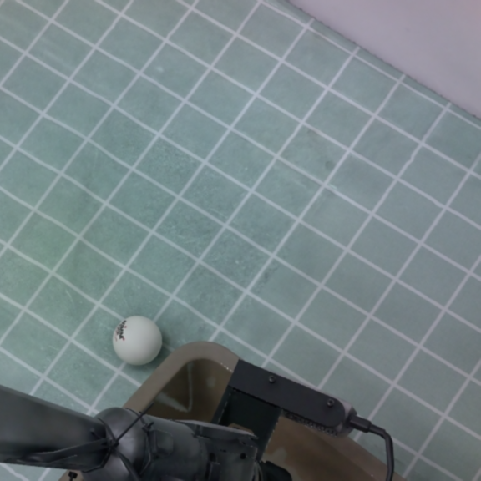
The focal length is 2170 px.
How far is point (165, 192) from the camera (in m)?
1.848
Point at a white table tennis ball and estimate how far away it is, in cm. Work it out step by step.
Location: (136, 342)
Edge pixels: (112, 340), (161, 340)
Apparent size = 161 - 112 = 49 px
Real size ≈ 4.0 cm
Depth = focal length * real size / apparent size = 2170 * 4.0 / 49 = 177.1 cm
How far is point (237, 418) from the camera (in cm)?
157.8
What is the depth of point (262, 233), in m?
1.829
